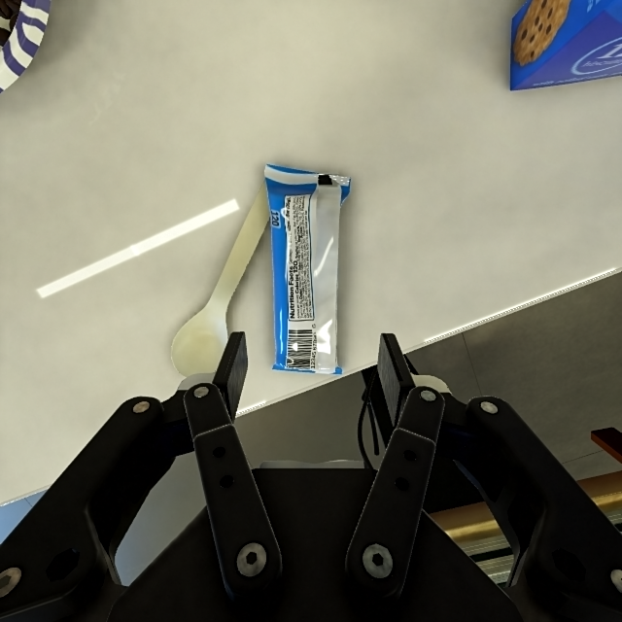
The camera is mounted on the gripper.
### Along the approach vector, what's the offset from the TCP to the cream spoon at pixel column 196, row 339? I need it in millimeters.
57 mm.

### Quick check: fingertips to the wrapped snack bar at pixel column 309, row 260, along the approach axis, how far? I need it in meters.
Estimated 0.052 m.

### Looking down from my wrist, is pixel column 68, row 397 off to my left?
yes

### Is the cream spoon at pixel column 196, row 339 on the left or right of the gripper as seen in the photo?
Left, I think.

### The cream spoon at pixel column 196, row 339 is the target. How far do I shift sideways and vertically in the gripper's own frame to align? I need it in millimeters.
Shift 81 mm left and 37 mm down.

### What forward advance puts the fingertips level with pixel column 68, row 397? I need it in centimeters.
Still 4.8 cm.

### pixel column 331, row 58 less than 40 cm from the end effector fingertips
yes

